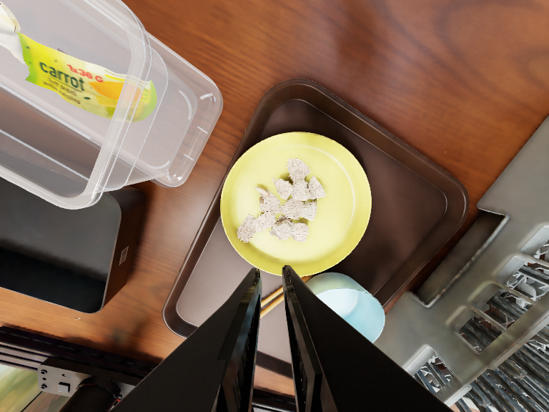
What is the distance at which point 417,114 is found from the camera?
19.1cm

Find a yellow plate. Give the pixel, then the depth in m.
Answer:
(327, 238), 0.226 m

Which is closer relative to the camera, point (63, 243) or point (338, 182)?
point (338, 182)

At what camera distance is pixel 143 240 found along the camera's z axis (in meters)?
0.236

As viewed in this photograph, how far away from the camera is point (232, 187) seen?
0.202 metres

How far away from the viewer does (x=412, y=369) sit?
21.7cm

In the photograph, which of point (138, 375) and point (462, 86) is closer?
point (462, 86)

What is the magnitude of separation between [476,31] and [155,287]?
52.8 cm

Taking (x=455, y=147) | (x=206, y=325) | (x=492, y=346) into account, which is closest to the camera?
(x=206, y=325)

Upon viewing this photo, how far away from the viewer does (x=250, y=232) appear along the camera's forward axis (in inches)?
8.59

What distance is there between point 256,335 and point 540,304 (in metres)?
0.272

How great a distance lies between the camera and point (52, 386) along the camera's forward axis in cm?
27.0

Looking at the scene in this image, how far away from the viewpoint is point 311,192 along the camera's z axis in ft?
0.653

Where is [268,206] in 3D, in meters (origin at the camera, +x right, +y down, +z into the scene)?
(-0.008, 0.000, 0.208)

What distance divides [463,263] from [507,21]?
11.03 inches

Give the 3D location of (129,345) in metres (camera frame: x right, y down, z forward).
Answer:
(-0.267, 0.256, 0.293)

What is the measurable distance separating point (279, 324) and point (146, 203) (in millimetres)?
283

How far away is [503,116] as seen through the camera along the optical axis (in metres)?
0.192
